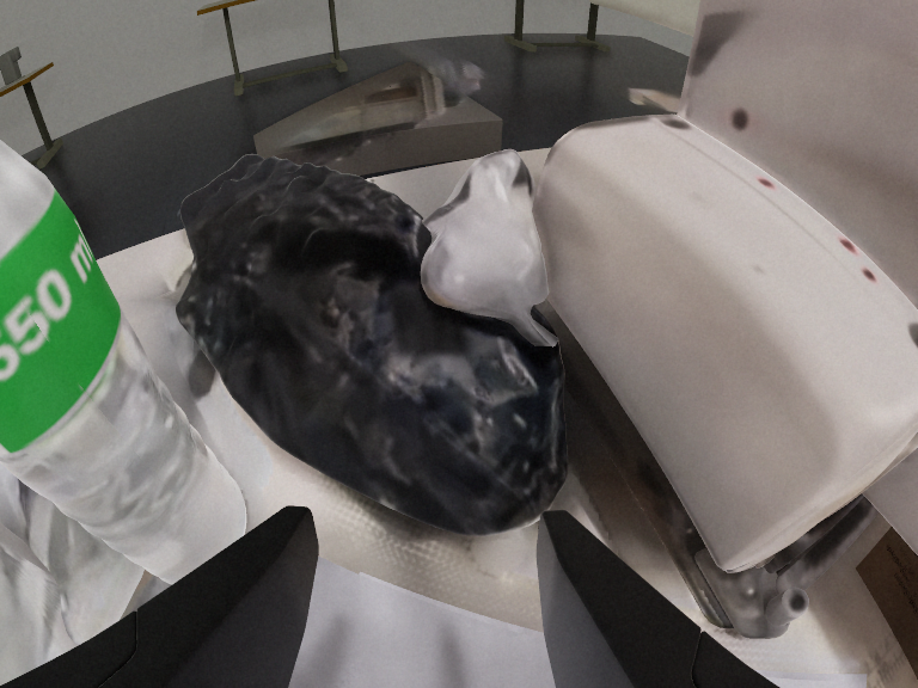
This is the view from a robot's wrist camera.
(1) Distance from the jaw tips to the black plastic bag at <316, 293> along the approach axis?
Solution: 143 millimeters.
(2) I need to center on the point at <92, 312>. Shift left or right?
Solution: Left.
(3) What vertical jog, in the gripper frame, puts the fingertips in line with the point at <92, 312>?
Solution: Up by 31 millimeters.
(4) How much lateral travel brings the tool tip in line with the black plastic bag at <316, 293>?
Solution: Left by 59 millimeters.
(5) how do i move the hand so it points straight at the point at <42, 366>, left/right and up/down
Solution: Left by 94 millimeters, up by 23 millimeters.
